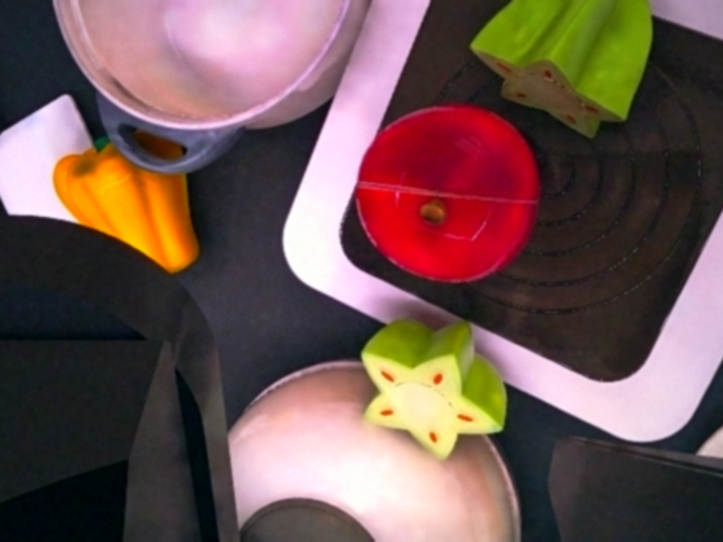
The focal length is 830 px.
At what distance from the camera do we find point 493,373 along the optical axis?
27.5 centimetres

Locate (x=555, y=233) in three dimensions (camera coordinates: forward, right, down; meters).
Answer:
(0.274, 0.064, -0.012)

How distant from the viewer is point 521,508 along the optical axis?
321 millimetres

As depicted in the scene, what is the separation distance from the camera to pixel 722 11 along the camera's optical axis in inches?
10.00

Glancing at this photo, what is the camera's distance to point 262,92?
1.089 feet

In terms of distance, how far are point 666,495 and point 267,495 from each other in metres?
0.201

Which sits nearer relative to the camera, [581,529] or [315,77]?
[581,529]

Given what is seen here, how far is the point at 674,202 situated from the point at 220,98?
7.07 inches

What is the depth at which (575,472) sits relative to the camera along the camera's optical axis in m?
0.127

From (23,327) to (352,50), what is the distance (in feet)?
0.928

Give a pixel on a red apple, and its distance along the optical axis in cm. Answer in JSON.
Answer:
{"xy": [433, 156], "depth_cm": 23.0}

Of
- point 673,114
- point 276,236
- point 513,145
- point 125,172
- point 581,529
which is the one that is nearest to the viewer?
point 581,529

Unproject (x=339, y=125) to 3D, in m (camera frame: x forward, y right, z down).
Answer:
(0.293, -0.008, -0.052)

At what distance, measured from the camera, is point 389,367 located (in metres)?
0.264

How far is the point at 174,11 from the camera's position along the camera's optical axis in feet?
1.117

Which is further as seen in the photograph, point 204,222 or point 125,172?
point 204,222

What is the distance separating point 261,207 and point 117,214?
59 millimetres

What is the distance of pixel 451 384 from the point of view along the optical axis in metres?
0.257
